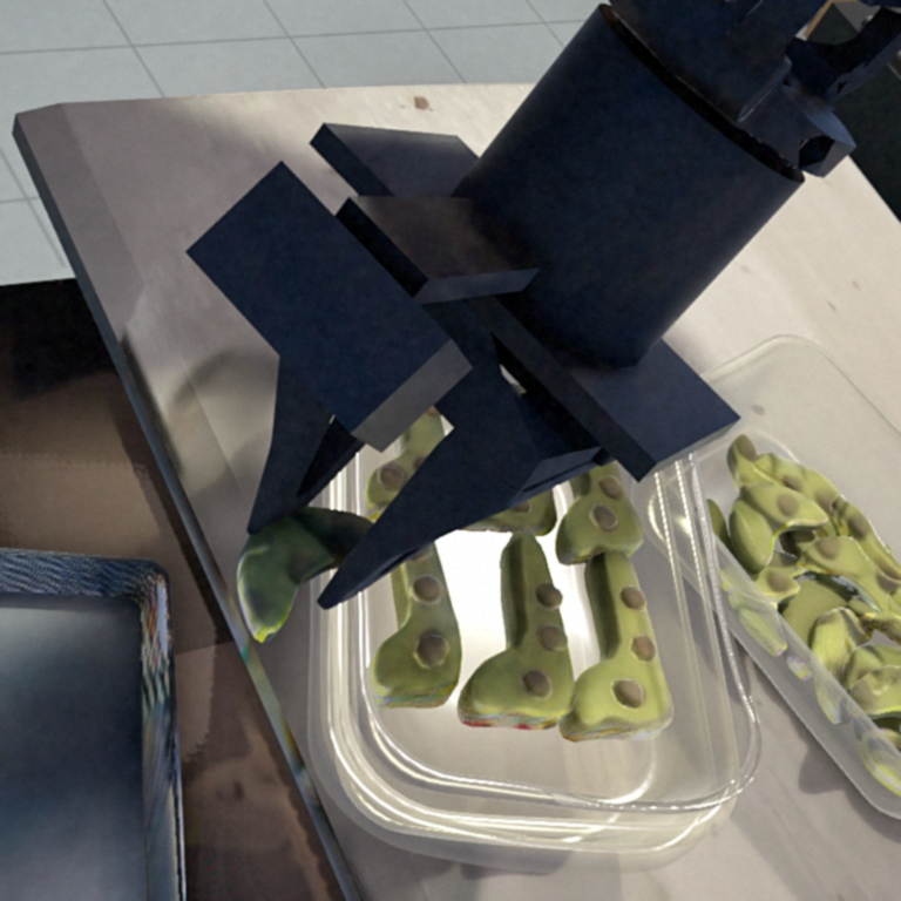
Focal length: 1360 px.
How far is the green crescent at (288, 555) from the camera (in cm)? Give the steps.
Real size ≈ 1.8 cm
Endpoints: (261, 530), (312, 578)
Apparent size = sqrt((312 - 261)^2 + (578 - 530)^2) = 70 px
Distance = focal length * real size / apparent size = 1360 * 1.8 / 70 = 35.0 cm
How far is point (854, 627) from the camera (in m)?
0.514
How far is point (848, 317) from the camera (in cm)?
65.9
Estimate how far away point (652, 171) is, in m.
0.267
